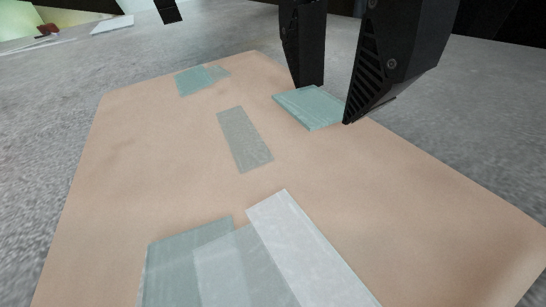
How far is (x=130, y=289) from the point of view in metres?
0.091

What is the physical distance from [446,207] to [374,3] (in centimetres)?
10.9

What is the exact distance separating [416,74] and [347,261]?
0.312 feet

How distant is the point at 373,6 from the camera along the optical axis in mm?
81

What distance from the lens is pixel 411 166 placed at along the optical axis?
0.394 ft

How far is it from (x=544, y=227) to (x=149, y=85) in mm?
378

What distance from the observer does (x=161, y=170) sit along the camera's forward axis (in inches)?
5.68

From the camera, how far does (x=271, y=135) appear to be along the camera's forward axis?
0.517ft

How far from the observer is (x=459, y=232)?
0.091m

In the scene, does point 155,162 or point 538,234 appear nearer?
point 538,234

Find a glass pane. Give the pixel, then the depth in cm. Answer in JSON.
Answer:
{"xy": [327, 109], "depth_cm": 13.6}

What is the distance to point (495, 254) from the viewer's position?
8.3 centimetres

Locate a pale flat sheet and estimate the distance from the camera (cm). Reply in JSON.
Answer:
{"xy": [107, 27], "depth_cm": 74.6}

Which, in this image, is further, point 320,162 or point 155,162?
point 155,162

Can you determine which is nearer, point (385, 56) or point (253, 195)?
point (385, 56)

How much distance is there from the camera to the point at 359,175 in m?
0.120

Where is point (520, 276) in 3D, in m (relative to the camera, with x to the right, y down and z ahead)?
(0.104, 0.052, 0.077)

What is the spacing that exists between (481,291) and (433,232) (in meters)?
0.025

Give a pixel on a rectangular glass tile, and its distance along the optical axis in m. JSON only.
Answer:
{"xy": [256, 152], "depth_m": 0.142}

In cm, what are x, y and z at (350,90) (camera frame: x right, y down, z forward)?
(4.8, -3.9, 11.4)
